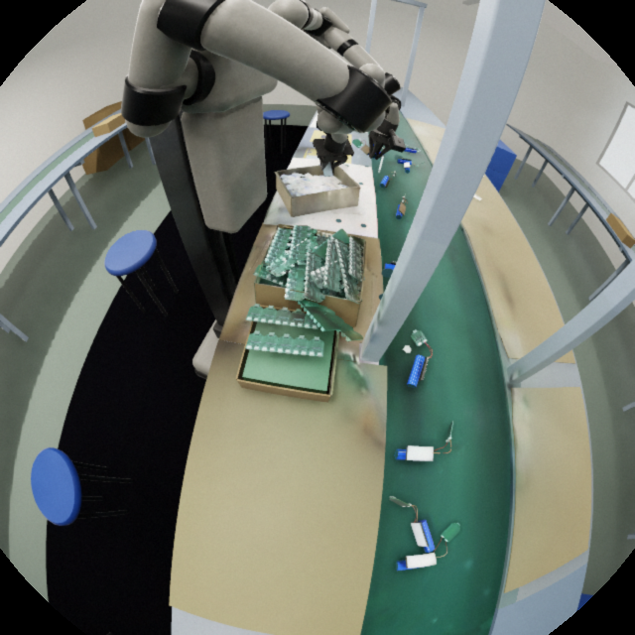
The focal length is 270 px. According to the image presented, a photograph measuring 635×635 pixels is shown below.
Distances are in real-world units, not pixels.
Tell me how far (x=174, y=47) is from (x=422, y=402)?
0.704 meters

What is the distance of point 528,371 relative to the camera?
462 mm

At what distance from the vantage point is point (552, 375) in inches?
21.00

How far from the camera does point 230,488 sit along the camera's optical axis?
1.265ft

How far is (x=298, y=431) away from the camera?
453 mm

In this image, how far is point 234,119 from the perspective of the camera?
0.367 meters

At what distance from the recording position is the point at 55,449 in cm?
56.0

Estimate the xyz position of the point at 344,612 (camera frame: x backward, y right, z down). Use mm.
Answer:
(-265, 47, 513)

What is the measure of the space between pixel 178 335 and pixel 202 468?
1110 mm

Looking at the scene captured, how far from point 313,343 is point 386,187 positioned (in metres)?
0.752

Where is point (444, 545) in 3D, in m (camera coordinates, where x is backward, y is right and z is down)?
(-0.344, 0.243, 0.434)

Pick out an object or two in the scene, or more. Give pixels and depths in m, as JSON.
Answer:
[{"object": "cardboard scrap box", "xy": [316, 205], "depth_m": 0.755}, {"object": "green panel", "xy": [296, 254], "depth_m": 0.563}]

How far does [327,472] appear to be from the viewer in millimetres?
415

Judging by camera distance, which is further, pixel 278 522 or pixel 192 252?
pixel 192 252

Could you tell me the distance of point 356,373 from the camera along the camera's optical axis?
519 millimetres

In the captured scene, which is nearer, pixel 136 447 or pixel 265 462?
pixel 265 462

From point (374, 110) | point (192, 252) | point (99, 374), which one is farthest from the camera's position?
point (99, 374)

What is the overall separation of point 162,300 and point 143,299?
0.148 meters
